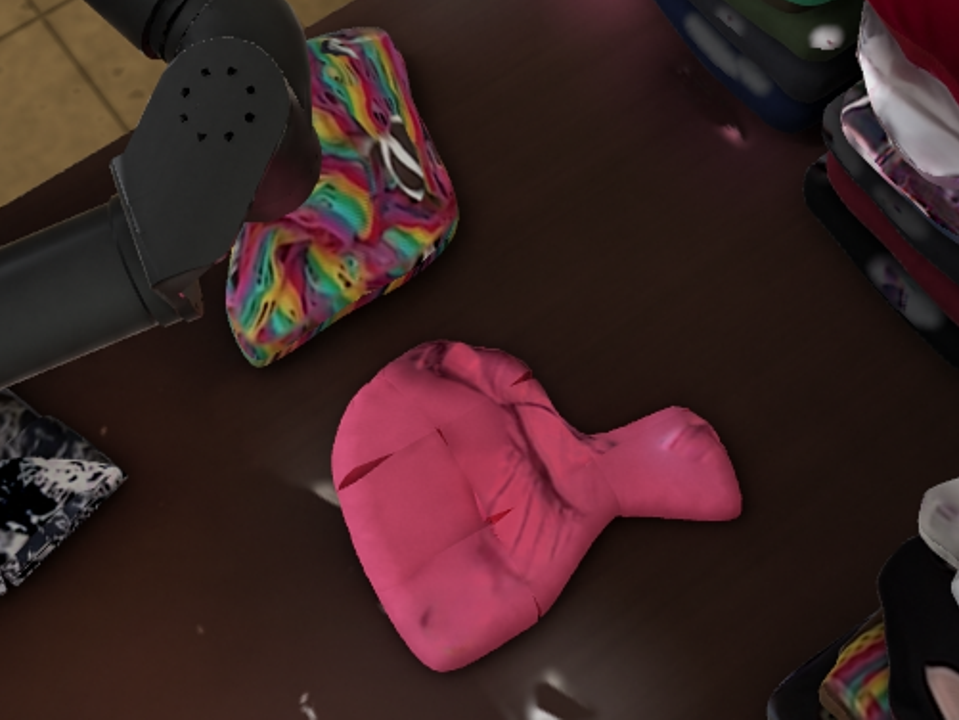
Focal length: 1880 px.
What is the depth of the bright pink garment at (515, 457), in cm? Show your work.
Real span ≈ 19.7 cm
Edges: (451, 340), (575, 567)
Apparent span = √((575 − 451)² + (567 − 340)²) = 259 px
Depth = focal length × real span ÷ apparent span = 1880 × 19.7 ÷ 259 = 143.0 cm
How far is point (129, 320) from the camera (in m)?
1.041
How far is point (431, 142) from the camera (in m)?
1.534
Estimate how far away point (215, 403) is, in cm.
146.0
